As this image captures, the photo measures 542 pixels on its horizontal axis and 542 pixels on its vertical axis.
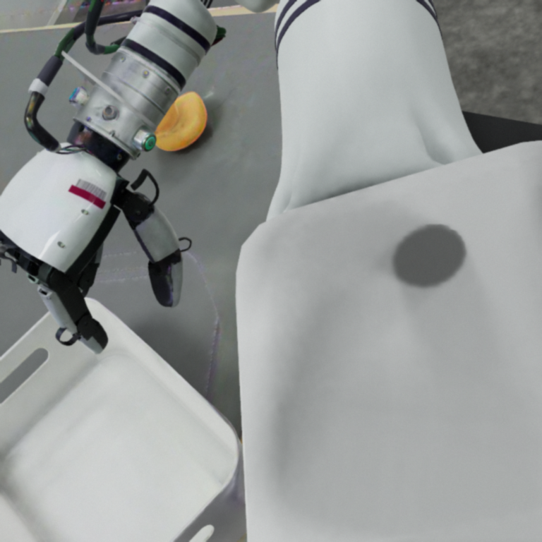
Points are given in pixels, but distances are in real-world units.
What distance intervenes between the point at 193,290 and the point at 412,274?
2.223 ft

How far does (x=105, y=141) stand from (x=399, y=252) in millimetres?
440

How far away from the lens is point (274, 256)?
1.202ft

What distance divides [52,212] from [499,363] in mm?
489

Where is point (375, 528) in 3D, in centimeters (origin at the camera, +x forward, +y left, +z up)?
(29.5, -3.1, -7.7)

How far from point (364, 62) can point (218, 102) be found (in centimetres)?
72.8

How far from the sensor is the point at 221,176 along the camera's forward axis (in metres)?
1.079

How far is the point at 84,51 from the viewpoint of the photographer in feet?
4.255

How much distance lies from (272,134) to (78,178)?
38.8 centimetres

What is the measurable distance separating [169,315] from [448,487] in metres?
0.723

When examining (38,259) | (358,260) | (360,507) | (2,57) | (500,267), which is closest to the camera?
(360,507)

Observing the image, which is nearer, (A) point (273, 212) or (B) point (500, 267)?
(B) point (500, 267)

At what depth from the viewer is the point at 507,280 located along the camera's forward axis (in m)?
0.325

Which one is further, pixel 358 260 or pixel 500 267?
pixel 358 260

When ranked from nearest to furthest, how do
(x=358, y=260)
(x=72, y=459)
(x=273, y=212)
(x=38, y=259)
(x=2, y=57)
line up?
(x=358, y=260), (x=273, y=212), (x=38, y=259), (x=72, y=459), (x=2, y=57)

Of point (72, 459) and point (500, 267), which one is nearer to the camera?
point (500, 267)

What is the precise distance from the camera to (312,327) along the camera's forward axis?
1.125 ft

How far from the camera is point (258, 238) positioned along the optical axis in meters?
0.379

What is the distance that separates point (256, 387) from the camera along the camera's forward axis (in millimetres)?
342

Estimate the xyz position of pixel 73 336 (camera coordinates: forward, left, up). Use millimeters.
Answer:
(796, 159, -52)

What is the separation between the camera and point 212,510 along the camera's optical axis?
0.772 metres

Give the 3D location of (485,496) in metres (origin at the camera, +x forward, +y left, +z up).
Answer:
(0.288, -0.062, -0.066)

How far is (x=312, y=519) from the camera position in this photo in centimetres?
30.4
